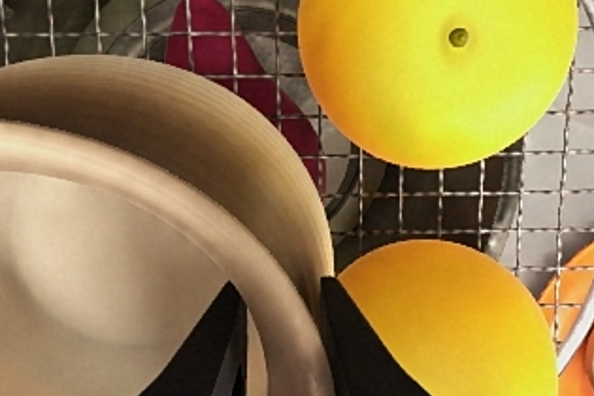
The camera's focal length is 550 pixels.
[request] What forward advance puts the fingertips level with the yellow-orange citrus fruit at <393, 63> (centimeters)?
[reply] Approx. 4.1 cm.
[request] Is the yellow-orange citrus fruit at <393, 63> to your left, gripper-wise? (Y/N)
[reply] N.
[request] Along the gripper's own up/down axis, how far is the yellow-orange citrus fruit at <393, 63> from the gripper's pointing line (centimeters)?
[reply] 3.4 cm up.
